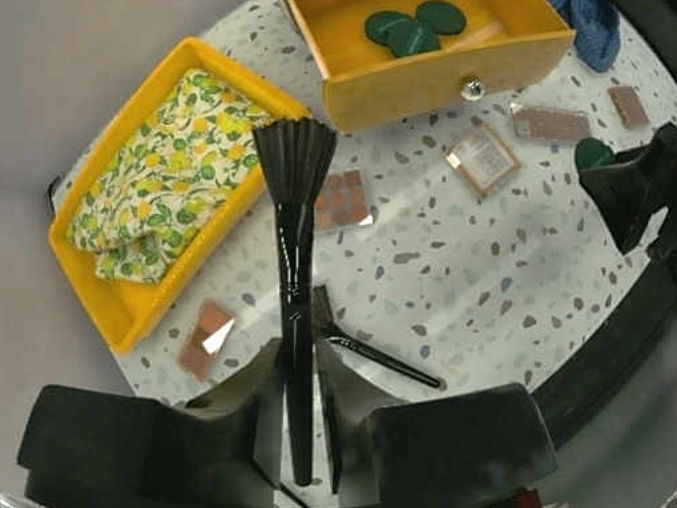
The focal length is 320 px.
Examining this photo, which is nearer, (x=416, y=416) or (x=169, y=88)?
(x=416, y=416)

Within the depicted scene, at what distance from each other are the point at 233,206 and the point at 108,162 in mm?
249

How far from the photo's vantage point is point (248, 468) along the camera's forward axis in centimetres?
6.4

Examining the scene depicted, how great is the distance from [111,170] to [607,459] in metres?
0.86

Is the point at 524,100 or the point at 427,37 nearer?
the point at 427,37

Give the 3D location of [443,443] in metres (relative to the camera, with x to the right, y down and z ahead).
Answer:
(0.011, 0.019, 0.027)

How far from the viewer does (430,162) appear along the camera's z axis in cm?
34.9

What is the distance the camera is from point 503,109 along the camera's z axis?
1.119 ft

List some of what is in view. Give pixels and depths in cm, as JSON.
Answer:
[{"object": "yellow tray", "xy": [109, 299], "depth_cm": 36.5}, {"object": "black makeup brush", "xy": [289, 156], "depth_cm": 13.0}, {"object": "square compact", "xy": [475, 150], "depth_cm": 33.2}, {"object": "long clear palette", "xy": [557, 124], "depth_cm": 32.0}, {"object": "fan shaped makeup brush", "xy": [319, 314], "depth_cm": 34.4}]

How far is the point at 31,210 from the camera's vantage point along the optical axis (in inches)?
15.15

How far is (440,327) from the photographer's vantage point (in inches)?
13.30

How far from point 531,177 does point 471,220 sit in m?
0.10

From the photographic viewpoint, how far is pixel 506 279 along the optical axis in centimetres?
33.2

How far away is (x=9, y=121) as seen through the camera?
0.864 ft

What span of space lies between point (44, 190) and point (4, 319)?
0.30 m

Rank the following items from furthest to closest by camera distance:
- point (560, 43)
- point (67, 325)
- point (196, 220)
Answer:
point (67, 325) > point (196, 220) > point (560, 43)

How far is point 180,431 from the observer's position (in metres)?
0.03

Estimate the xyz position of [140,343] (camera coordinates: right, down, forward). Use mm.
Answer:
(-282, 130, 380)
